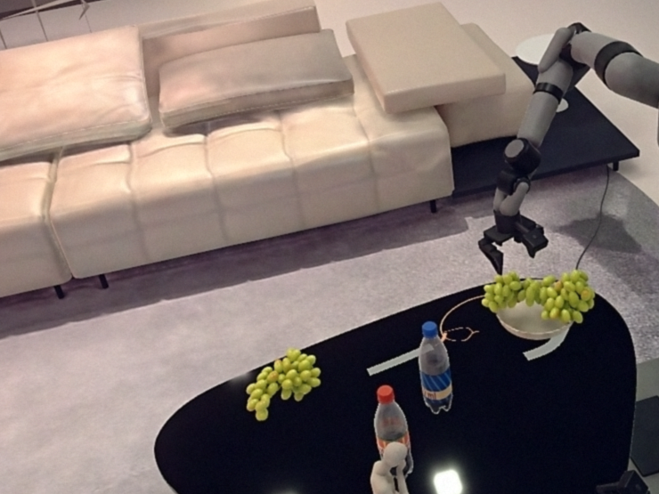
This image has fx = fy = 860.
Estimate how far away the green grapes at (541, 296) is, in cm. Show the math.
True size ≈ 25.6 cm
Edges: (484, 296), (594, 296)
Apparent size = 594 − 484 = 110 px
Depth = focal length × true size ÷ apparent size = 860 × 25.6 ÷ 110 = 200.1 cm
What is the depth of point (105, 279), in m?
3.030
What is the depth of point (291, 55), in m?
3.307
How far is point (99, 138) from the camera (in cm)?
318.1
